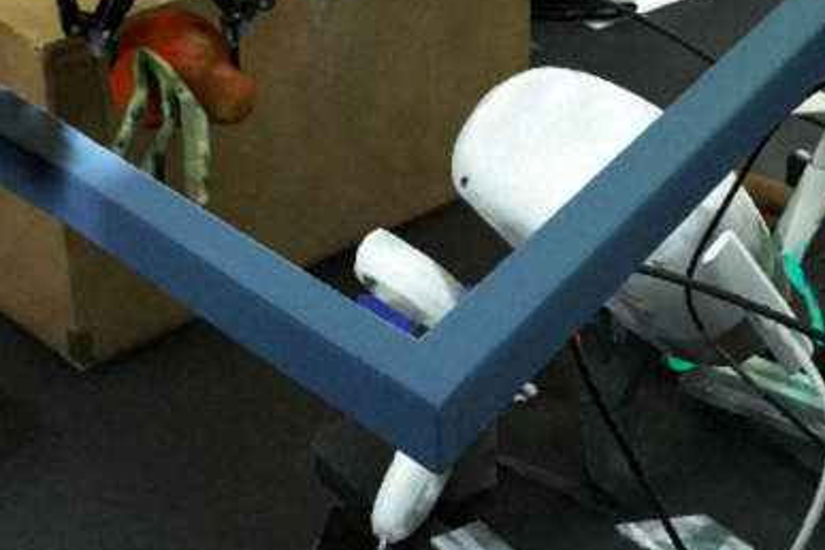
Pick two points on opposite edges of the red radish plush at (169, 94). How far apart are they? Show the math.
Real size ≈ 8.4 cm
Edges: (113, 66), (231, 125)
Size in the image = √((231 − 113)² + (125 − 66)²) = 132 px
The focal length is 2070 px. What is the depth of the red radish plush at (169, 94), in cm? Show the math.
Distance from the camera = focal length × real size / size in the image = 2070 × 8.4 / 132 = 131.7 cm
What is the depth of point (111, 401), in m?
1.492
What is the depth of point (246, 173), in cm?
155.9
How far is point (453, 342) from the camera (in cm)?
47.6
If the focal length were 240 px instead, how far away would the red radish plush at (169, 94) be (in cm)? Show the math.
Distance from the camera = focal length × real size / size in the image = 240 × 8.4 / 132 = 15.3 cm
